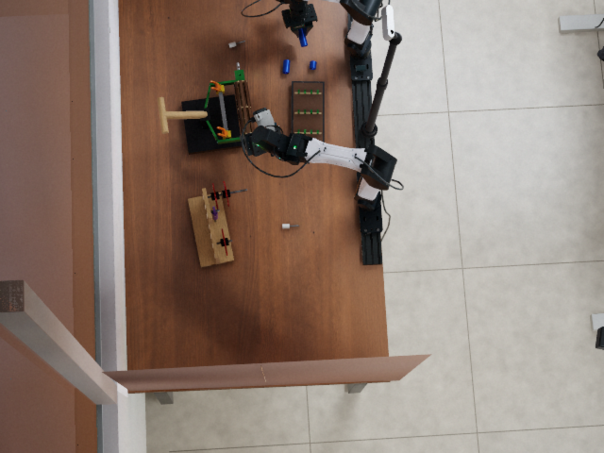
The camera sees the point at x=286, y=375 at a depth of 3.85 m.
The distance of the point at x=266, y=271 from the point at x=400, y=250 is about 0.93 m.
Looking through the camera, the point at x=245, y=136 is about 4.10 m away.
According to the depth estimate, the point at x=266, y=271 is 4.29 m from the camera.
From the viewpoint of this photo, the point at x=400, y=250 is 5.09 m away.
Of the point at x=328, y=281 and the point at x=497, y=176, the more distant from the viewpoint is the point at x=497, y=176.
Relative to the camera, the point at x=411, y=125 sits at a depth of 5.19 m.
